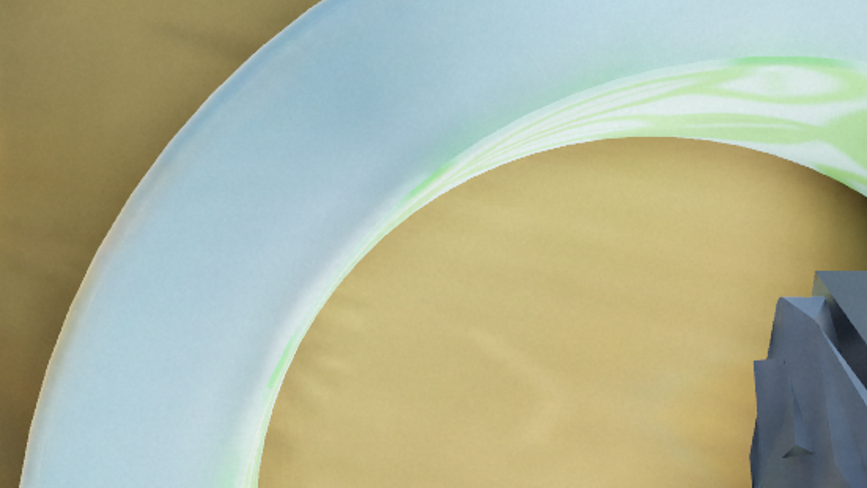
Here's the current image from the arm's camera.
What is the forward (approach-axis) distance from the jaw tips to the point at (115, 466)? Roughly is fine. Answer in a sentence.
Looking down the gripper's axis, the fingertips are behind the point at (115, 466) by 0.03 m.

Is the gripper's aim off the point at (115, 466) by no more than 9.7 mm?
no

